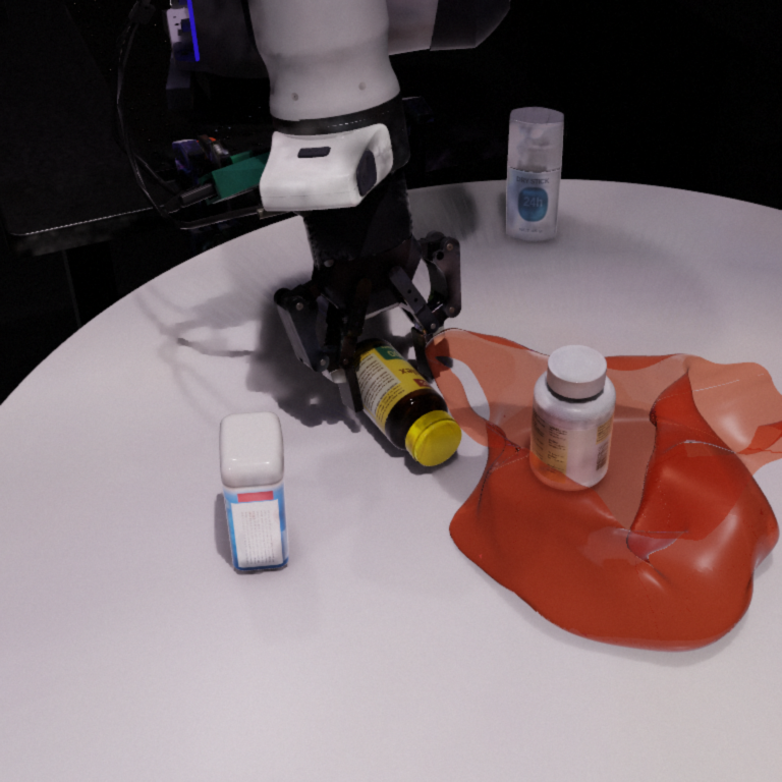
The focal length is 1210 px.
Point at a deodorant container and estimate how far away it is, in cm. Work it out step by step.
Pixel: (525, 196)
Edge pixels: (506, 201), (558, 205)
Size in the image = sqrt((558 - 506)^2 + (205 - 201)^2) = 52 px
Physical size ≈ 4.7 cm
Distance from the camera = focal length * physical size / size in the image = 1210 * 4.7 / 52 = 109.4 cm
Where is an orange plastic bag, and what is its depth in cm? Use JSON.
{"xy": [684, 561], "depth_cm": 74.5}
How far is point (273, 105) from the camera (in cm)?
78.5
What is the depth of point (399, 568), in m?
0.806
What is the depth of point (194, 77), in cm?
134.2
